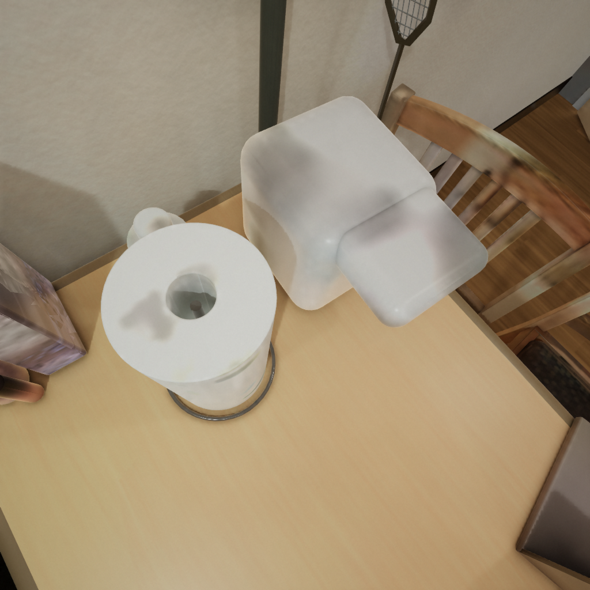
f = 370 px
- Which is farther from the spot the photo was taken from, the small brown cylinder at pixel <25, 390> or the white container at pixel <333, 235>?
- The small brown cylinder.
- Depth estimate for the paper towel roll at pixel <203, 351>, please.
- 28 centimeters.
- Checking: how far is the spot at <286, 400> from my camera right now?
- 55 centimeters.
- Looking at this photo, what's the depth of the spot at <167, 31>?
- 41 centimeters.
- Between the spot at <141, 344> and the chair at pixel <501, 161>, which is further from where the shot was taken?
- The chair at pixel <501, 161>.
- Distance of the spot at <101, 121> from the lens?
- 44 centimeters.
